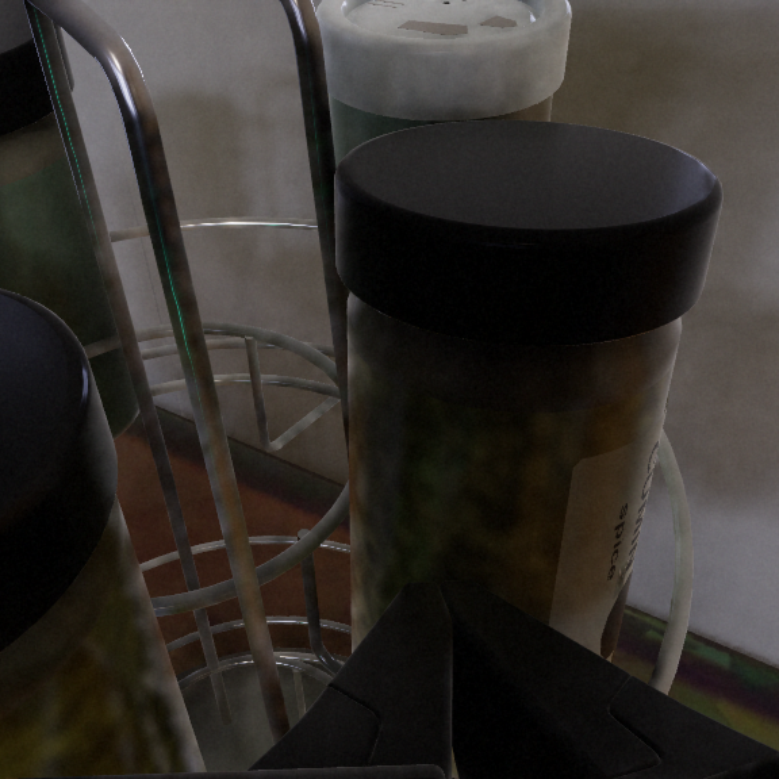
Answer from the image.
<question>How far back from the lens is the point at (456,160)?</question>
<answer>10.3 centimetres</answer>
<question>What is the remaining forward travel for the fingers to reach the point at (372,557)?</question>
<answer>1.1 centimetres</answer>
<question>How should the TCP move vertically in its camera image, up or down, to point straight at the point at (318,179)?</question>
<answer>Up</answer>
